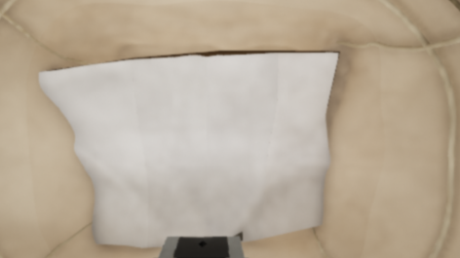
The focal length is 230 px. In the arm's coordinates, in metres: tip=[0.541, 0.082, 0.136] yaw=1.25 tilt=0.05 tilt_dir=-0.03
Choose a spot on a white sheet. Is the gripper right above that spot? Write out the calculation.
White sheet: pixel (214, 172)
Where the gripper would land: (208, 165)
Error right in the image ≈ 0.006 m
Error up in the image ≈ -0.009 m
Image right, in the arm's axes = (cos(yaw), sin(yaw)) = (cos(1.25), sin(1.25)) = (0.315, 0.949)
Image up, in the arm's axes = (-sin(yaw), cos(yaw)) = (-0.949, 0.315)
Move = error right * image right + error up * image up = 0.006 * (0.315, 0.949) + (-0.009) * (-0.949, 0.315) = (0.010, 0.003) m
New position = tip + move = (0.541, 0.082) + (0.010, 0.003) = (0.551, 0.085) m
Distance to move = sqrt(0.010^2 + 0.003^2) = 0.010 m
Lined up (within 0.02 m)? 0.010 < 0.02, so yes
